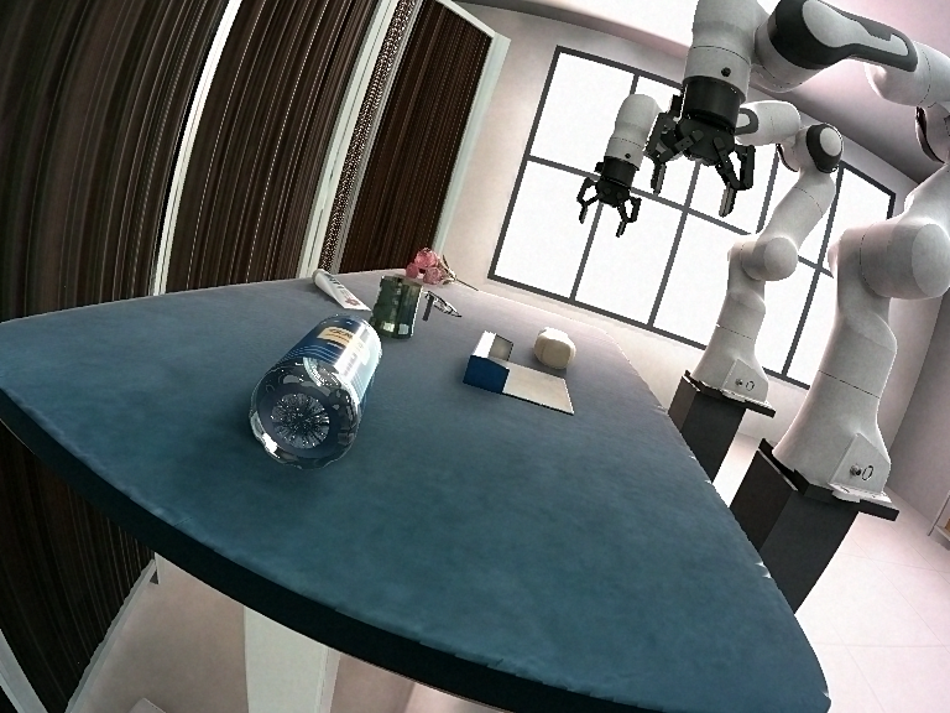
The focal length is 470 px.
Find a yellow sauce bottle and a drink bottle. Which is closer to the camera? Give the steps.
Yellow sauce bottle: pixel (554, 349), depth ≈ 75.0 cm
Drink bottle: pixel (287, 407), depth ≈ 26.1 cm
Depths: 26.1 < 75.0
Answer: drink bottle
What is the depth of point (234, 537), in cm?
19.9
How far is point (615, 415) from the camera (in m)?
0.599
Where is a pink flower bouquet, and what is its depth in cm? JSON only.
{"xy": [427, 256], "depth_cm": 132.3}
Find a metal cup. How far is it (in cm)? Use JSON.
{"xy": [401, 317], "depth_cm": 64.1}
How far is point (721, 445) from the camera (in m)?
0.996
